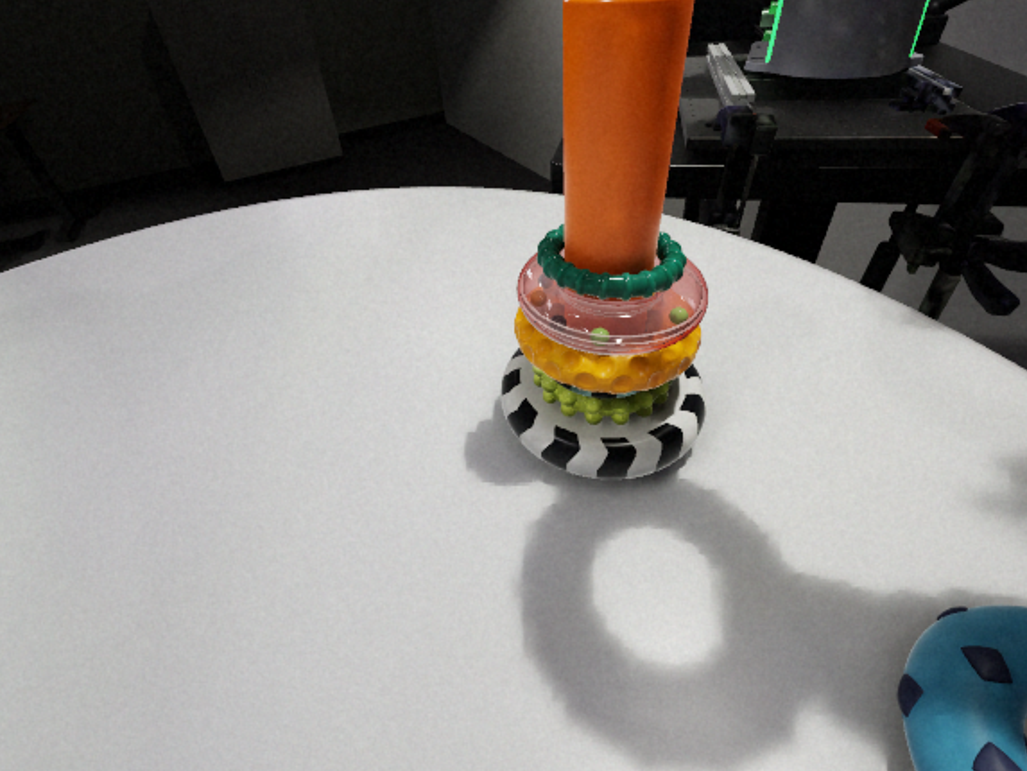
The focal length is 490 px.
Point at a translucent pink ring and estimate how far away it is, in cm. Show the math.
Location: (590, 334)
Endpoints: (518, 302), (705, 308)
Apparent span = √((705 - 518)² + (308 - 302)²) = 187 px
Physical span ≈ 7.6 cm
Depth = focal length · physical span / apparent span = 490 · 7.6 / 187 = 19.9 cm
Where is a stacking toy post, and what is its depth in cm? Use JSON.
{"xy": [644, 33], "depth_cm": 14.3}
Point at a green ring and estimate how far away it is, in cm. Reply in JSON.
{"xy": [626, 407], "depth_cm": 22.0}
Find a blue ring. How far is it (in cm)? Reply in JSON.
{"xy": [977, 684], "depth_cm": 13.9}
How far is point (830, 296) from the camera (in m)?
0.329
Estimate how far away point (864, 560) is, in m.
0.195
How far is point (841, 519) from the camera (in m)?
0.209
